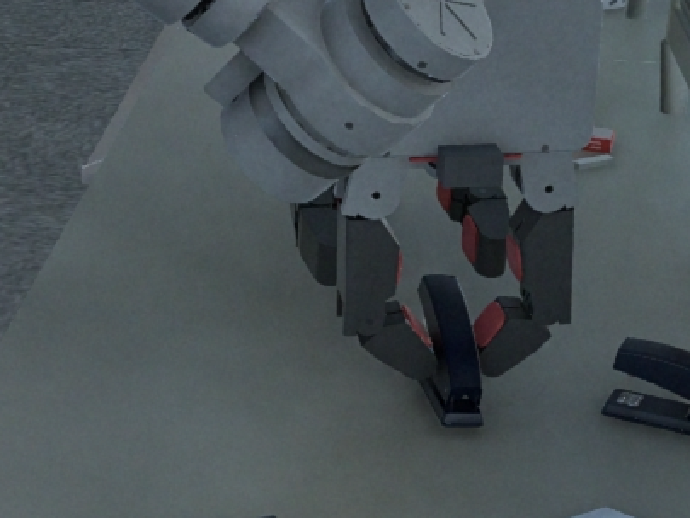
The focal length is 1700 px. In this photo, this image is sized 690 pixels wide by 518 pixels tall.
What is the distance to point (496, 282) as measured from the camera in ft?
4.745

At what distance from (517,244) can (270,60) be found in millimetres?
367

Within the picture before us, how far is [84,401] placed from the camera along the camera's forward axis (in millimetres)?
1226

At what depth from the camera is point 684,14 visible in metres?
1.799

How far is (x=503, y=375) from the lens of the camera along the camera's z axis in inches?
50.55

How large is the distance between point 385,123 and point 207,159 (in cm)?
84.2

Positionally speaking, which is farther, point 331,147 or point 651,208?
point 651,208

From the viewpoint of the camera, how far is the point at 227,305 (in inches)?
54.51

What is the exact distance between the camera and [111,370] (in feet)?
4.173

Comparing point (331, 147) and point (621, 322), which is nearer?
point (331, 147)

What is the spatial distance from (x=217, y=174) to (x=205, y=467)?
1.863ft

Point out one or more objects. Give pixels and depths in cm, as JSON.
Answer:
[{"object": "dark stapler", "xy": [448, 331], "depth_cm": 121.4}]

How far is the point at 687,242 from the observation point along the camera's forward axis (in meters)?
1.542

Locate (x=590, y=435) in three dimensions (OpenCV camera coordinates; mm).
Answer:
(174, 125, 1202)

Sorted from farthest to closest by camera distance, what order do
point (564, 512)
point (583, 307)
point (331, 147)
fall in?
point (583, 307), point (564, 512), point (331, 147)

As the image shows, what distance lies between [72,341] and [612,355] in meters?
0.419

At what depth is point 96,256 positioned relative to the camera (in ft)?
4.822

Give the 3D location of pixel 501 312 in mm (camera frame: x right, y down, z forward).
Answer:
(112, 38, 1215)
